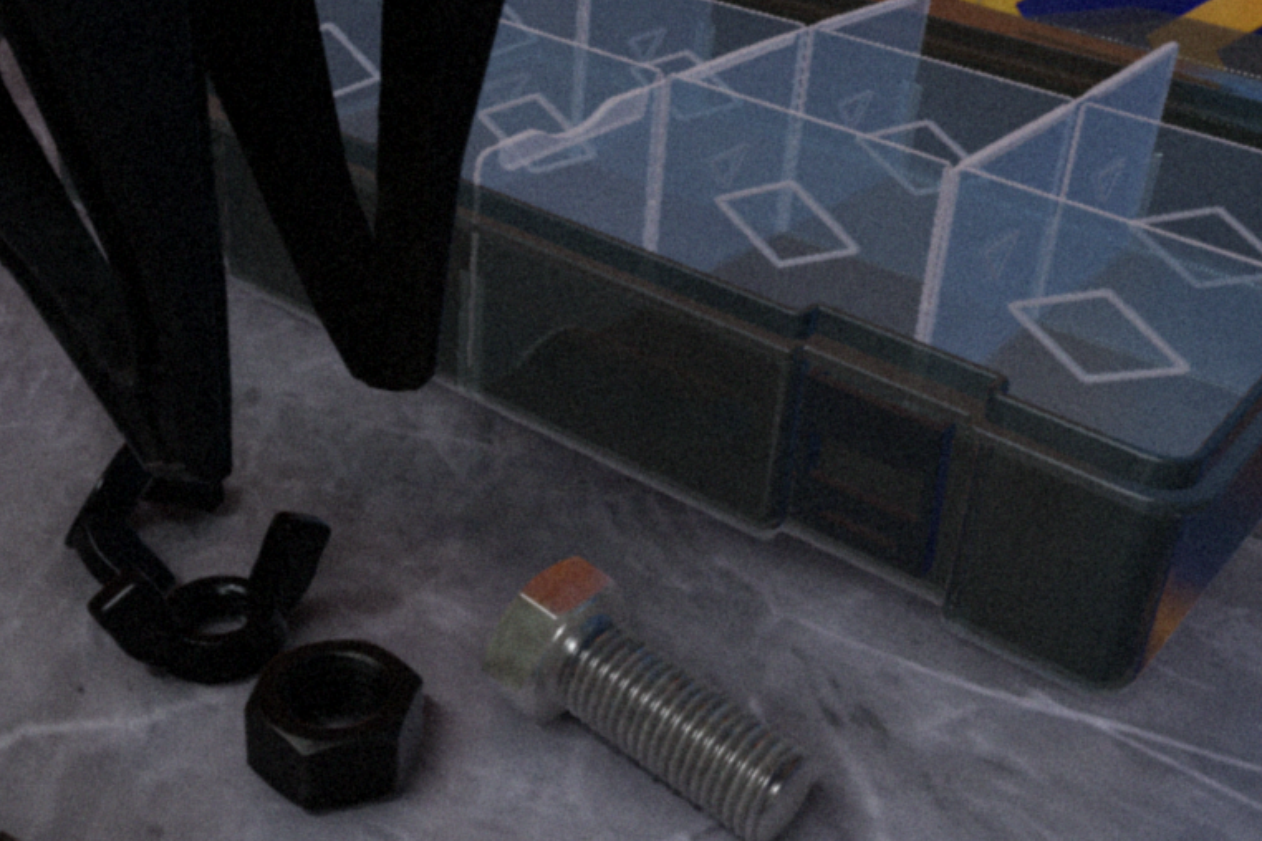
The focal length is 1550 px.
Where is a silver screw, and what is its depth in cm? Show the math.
Location: (714, 740)
Edge pixels: (508, 604), (794, 814)
Span in the image = √((794 - 508)² + (814 - 604)²) = 355 px
Real span ≈ 5.3 cm
Distance = focal length · real span / span in the image = 1550 · 5.3 / 355 = 23.1 cm
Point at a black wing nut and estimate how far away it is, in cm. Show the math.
Location: (168, 646)
Edge pixels: (119, 647), (314, 576)
Span in the image = √((314 - 119)² + (647 - 576)²) = 208 px
Real span ≈ 3.4 cm
Distance = focal length · real span / span in the image = 1550 · 3.4 / 208 = 25.3 cm
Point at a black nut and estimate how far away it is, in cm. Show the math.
Location: (295, 760)
Edge pixels: (245, 724), (422, 724)
Span in the image = 422 - 245 = 177 px
Real span ≈ 2.6 cm
Distance = focal length · real span / span in the image = 1550 · 2.6 / 177 = 22.8 cm
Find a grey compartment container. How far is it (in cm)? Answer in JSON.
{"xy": [1019, 356], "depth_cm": 31.2}
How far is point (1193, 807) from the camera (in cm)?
24.0
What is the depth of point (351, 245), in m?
0.23
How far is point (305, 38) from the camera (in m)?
0.23
